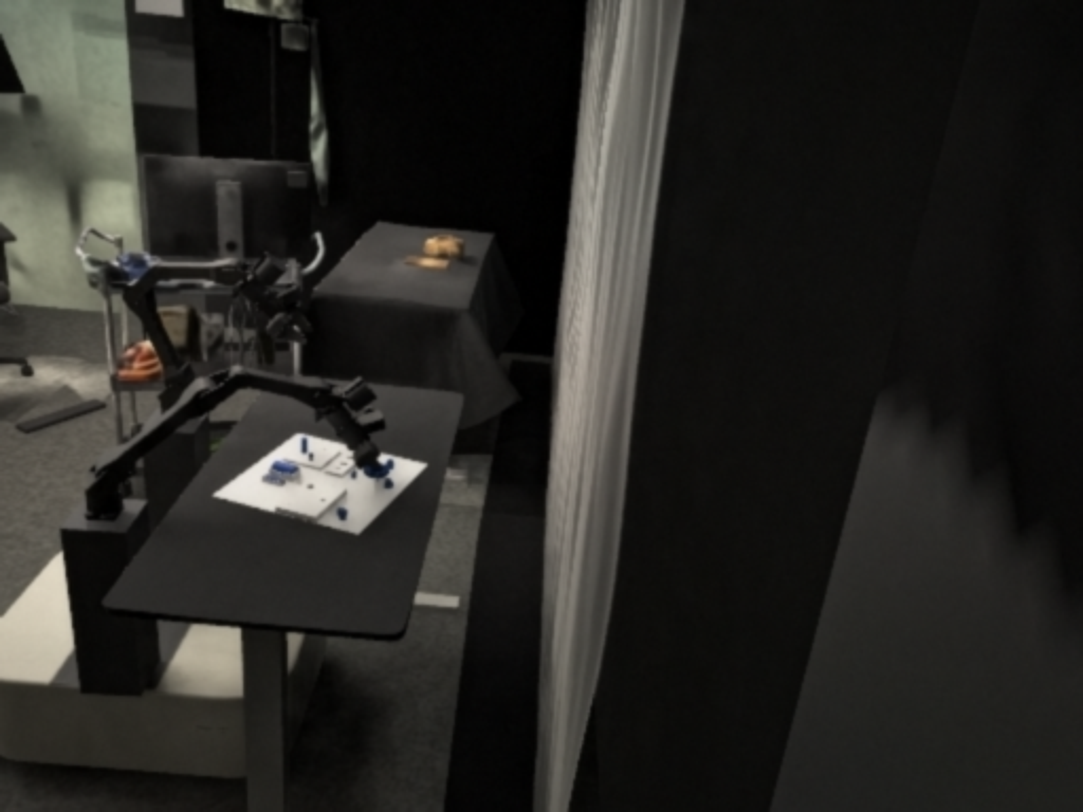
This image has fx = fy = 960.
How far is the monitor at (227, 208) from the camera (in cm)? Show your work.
True span ≈ 55.5 cm
Opposite edges: (146, 205), (310, 213)
Span in the image = √((310 − 146)² + (213 − 205)²) = 164 px
Distance = focal length × true span / span in the image = 960 × 55.5 / 164 = 324.9 cm
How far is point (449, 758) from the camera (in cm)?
258.2
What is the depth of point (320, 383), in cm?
221.1
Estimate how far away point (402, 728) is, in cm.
266.6
